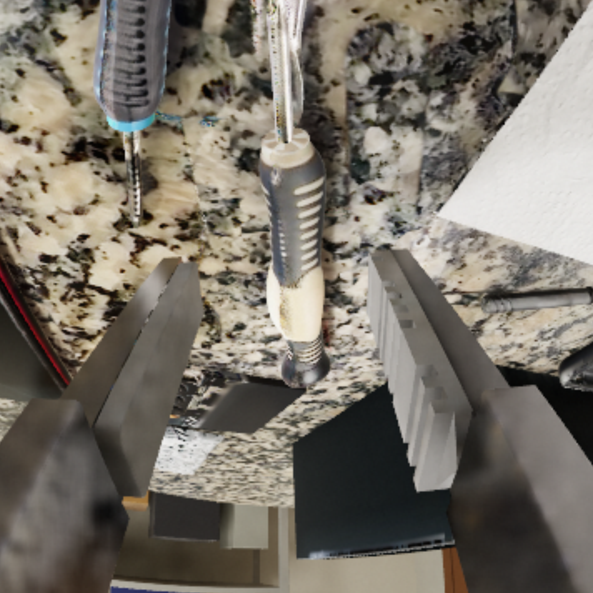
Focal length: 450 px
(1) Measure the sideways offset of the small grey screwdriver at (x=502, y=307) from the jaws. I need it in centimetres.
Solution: 6.7 to the right
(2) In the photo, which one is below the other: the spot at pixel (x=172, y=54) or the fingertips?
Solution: the fingertips
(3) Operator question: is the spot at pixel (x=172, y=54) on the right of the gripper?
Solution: no
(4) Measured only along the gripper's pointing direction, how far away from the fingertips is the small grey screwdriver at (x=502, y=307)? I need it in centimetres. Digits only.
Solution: 4.1
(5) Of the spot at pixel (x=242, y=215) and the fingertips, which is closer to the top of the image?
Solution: the spot at pixel (x=242, y=215)
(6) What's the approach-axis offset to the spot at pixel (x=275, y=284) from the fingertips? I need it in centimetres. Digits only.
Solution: 2.3
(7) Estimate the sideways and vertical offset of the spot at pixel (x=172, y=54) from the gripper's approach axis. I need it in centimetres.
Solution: 2.0 to the left / 4.1 up
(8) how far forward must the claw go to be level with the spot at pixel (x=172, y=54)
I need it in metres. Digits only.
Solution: 0.007
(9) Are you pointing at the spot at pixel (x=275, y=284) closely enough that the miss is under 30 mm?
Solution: yes
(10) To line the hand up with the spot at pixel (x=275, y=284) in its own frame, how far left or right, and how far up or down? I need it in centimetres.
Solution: 0.3 to the left / 1.1 down
